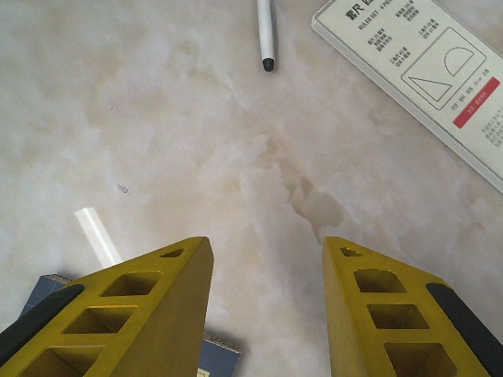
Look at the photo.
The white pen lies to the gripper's left.
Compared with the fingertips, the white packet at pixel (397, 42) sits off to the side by 3 in to the right.
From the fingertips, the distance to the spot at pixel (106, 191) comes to 6 in.
